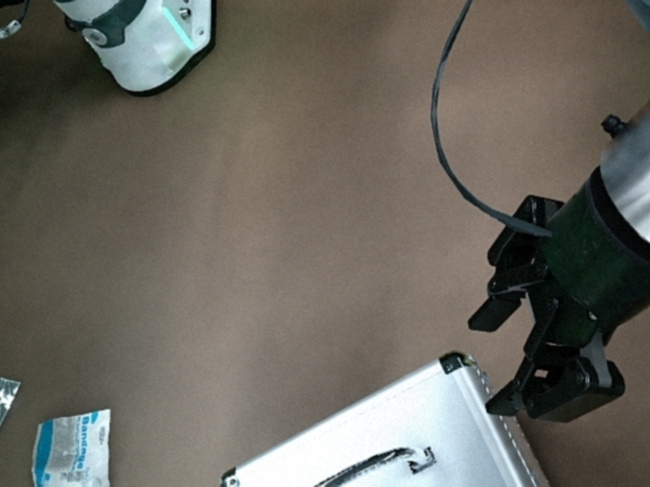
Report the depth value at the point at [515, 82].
108.9 centimeters.

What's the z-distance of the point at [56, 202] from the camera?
132.5 centimeters.

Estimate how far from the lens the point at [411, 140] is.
111.3 centimeters.

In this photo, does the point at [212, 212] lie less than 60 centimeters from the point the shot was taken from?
No.

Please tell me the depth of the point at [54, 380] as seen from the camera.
117.6 centimeters.

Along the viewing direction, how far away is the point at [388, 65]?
118.1 centimeters.

